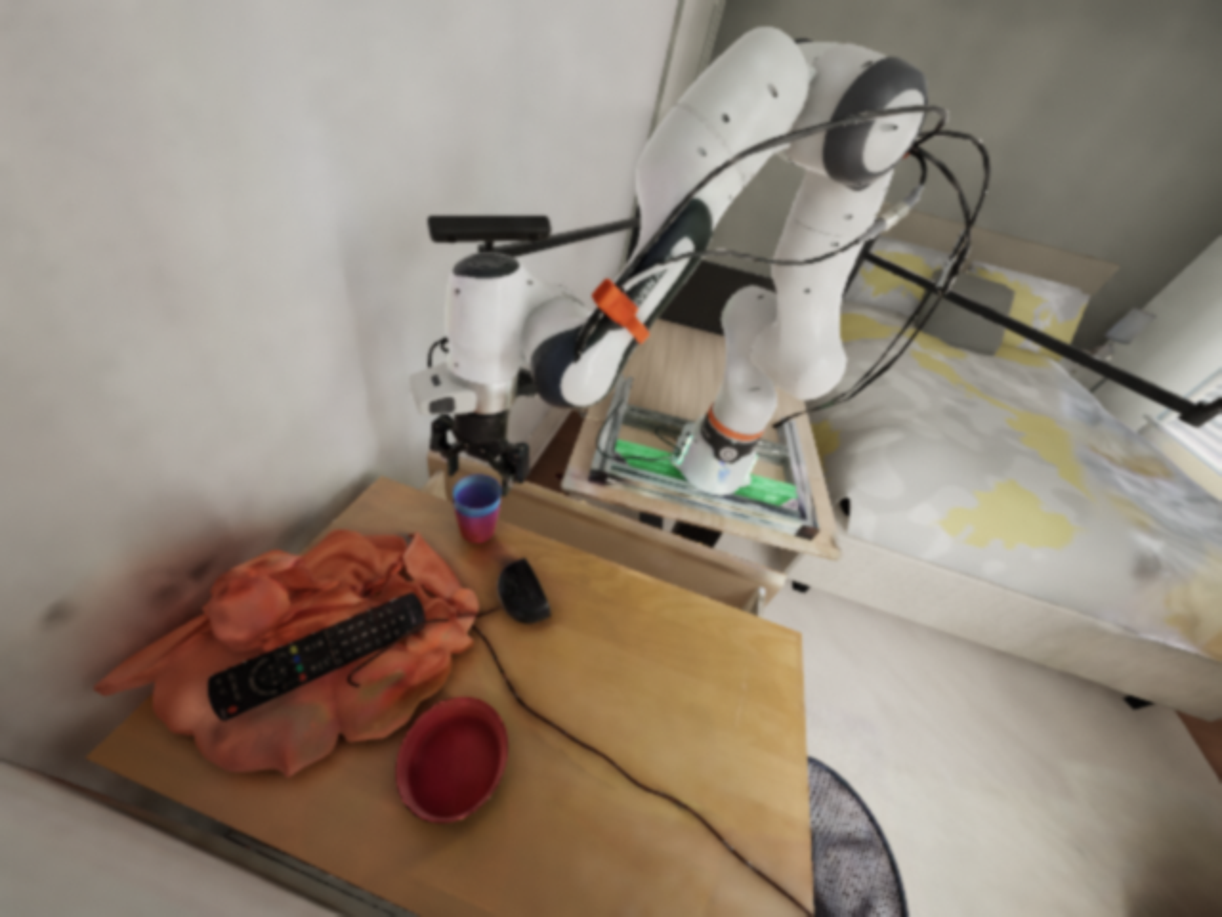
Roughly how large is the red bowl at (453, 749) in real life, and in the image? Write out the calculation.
Actual size ≈ 12.0 cm
Edges: (397, 759), (507, 759)
Size in the image = 507 − 397 = 110 px
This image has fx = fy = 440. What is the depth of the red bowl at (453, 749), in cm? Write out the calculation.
Depth = focal length × actual size / size in the image = 440 × 12.0 / 110 = 48.0 cm
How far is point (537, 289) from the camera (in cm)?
50.1
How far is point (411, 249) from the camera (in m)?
0.75
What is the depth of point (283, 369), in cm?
59.4
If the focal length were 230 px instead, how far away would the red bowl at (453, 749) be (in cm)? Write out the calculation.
Depth = focal length × actual size / size in the image = 230 × 12.0 / 110 = 25.1 cm
